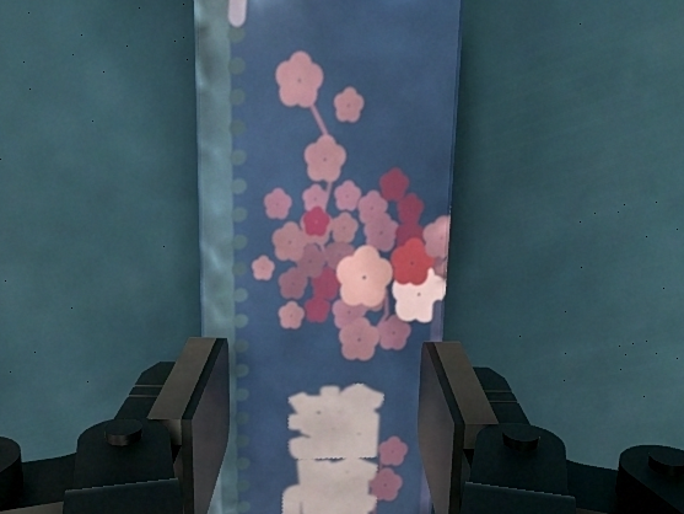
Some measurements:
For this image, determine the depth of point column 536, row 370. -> 209 millimeters.
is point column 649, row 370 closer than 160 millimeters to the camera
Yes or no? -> No.
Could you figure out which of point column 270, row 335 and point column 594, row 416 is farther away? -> Point column 594, row 416.
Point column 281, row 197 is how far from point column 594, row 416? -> 109 millimeters.
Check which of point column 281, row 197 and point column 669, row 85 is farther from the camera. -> Point column 669, row 85.
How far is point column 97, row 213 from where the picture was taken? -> 195 millimeters.
